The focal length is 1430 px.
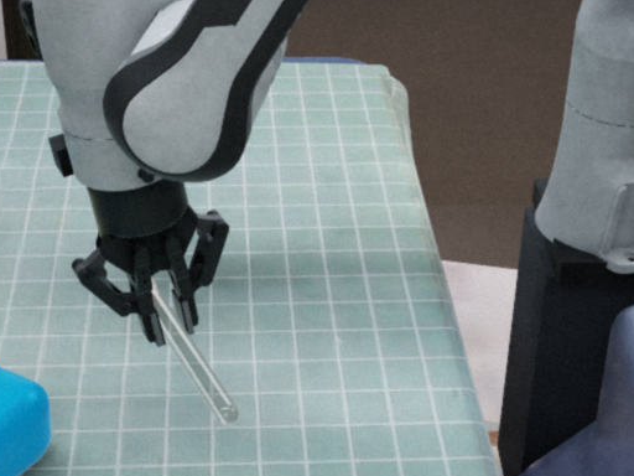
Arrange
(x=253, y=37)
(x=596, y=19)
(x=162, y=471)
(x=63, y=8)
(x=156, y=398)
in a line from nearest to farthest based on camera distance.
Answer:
(x=253, y=37) → (x=63, y=8) → (x=162, y=471) → (x=156, y=398) → (x=596, y=19)

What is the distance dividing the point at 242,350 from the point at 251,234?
205 mm

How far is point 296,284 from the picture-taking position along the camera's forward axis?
55.14 inches

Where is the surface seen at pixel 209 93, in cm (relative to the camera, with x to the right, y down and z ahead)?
(-6.9, -9.3, 92.1)

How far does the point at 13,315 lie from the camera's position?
1.342 m

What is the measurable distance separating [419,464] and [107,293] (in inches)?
11.45

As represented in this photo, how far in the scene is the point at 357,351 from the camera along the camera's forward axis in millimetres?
1307

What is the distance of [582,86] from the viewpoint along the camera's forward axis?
1.367 m

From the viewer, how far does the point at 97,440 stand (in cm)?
118.8

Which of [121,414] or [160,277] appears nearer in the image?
[121,414]

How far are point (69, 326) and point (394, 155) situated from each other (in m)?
0.478

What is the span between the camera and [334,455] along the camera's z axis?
3.870 feet

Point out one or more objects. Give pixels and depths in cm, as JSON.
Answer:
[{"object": "clear test tube", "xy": [181, 337], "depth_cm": 118.2}]

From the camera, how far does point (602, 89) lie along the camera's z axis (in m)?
1.350

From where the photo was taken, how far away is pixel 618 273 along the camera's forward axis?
4.625ft

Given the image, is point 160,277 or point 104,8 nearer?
point 104,8

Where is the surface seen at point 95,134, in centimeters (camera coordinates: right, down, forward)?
(-16.3, -7.6, 105.2)

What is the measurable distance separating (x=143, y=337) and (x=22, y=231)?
0.768ft
